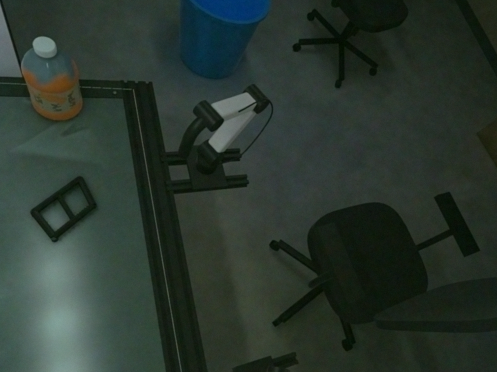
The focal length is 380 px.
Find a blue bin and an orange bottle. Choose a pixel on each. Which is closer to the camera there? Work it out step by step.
Blue bin: pixel (210, 50), depth ~ 199.1 cm
Orange bottle: pixel (50, 75), depth ~ 86.0 cm
Depths: 86.0 < 199.1
Answer: orange bottle
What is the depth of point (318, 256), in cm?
145.5
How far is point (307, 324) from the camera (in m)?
1.84
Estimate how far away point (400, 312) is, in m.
1.24
